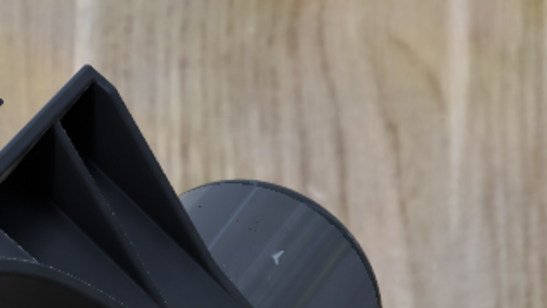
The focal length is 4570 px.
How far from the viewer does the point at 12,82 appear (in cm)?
129.5

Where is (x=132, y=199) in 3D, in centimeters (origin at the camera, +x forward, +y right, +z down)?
(101.3, -3.1, 1.0)

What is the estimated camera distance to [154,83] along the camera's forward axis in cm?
129.5

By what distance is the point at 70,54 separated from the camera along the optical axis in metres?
1.303

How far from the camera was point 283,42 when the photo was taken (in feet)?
4.287

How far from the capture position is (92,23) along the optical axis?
1.311 m

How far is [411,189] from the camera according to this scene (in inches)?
49.90

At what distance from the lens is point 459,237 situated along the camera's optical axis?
4.118 feet

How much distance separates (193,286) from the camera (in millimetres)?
1009

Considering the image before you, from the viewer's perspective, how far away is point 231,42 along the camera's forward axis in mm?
1306
